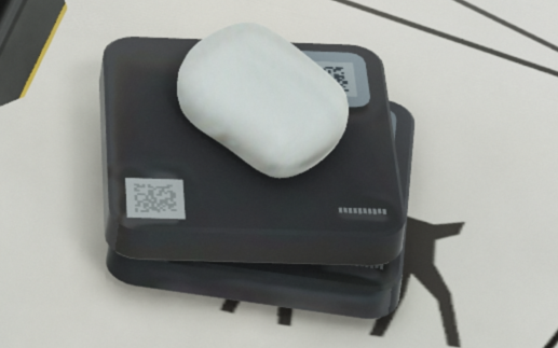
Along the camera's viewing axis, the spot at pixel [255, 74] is 1064 mm out.
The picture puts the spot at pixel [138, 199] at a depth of 1040 mm.
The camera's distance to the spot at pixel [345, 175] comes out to 1062 mm.
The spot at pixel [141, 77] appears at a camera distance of 1090 mm.
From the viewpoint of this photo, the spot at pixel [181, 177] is 1051 mm away.
